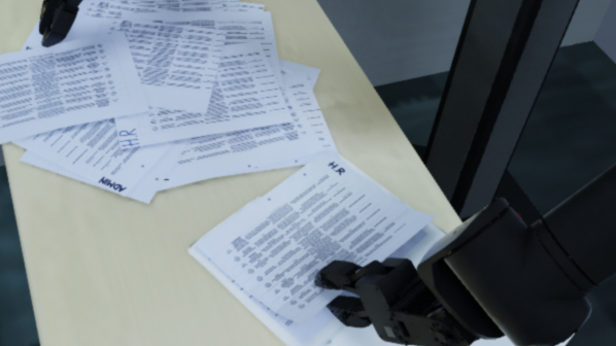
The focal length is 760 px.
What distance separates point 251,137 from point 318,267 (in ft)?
0.867

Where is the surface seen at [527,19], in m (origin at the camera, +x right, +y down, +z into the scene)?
(0.339, -0.237, 1.190)

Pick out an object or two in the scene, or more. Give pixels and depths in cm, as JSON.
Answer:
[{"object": "admin sheet", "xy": [118, 166], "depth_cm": 111.4}, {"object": "printed sheet", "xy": [47, 88], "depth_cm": 120.5}]

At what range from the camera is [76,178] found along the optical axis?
1094mm

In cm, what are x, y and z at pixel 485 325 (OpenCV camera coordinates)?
(16.7, 14.4, 71.6)

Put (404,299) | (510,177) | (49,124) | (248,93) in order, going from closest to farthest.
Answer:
(404,299)
(49,124)
(248,93)
(510,177)

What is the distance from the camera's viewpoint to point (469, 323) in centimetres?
71.2

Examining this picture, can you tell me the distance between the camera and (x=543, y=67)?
4.234 feet

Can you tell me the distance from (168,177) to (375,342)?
1.271ft

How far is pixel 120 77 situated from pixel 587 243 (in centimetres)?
83.2

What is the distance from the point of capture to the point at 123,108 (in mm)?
1183

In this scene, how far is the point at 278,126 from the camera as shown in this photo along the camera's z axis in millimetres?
1204

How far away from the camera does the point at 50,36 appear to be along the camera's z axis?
3.957 ft

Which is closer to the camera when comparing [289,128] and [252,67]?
[289,128]

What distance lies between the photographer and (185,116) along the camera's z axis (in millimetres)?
1186

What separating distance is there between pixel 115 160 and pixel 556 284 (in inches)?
27.51

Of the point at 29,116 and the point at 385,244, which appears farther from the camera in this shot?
the point at 29,116

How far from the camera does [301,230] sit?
3.502ft
